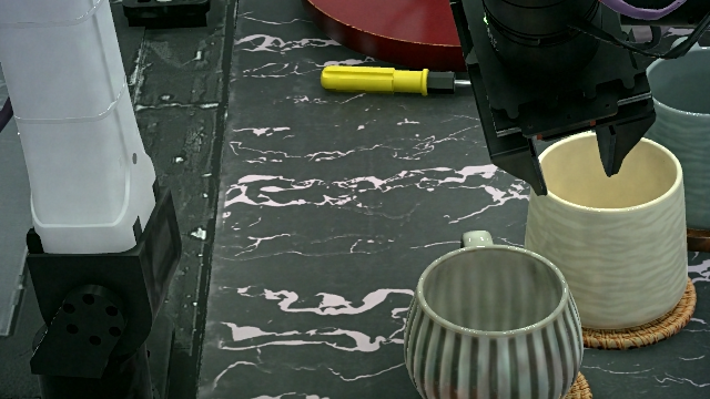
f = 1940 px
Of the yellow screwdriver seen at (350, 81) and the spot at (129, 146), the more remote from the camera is the yellow screwdriver seen at (350, 81).
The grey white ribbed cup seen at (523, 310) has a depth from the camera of 1.16 meters.
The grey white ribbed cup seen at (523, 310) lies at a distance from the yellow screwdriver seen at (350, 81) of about 0.34 meters.
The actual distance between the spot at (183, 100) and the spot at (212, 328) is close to 0.30 meters.
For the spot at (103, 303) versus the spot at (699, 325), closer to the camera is the spot at (103, 303).
